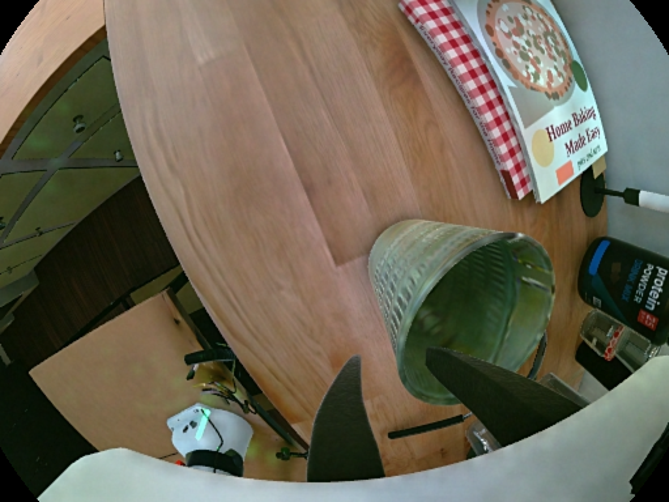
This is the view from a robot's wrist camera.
In the actual world, the point at column 426, row 426 is how far from the large black protein powder tub @ column 627, row 271? Answer: The actual distance between the point at column 426, row 426 and the large black protein powder tub @ column 627, row 271 is close to 39.0 cm.
hey which is further back, the red checked book @ column 480, row 97 or the candle holder @ column 589, row 188 Answer: Of the pair the red checked book @ column 480, row 97 and the candle holder @ column 589, row 188, the one farther out is the candle holder.
Estimate how far from the lens the large black protein powder tub @ column 627, row 271 is. Answer: In camera coordinates, the large black protein powder tub @ column 627, row 271 has a depth of 21.9 cm.
Which is farther away in this picture, the point at column 511, row 309 or the point at column 62, row 246? Answer: Of the point at column 511, row 309 and the point at column 62, row 246, the more remote from the camera is the point at column 62, row 246.
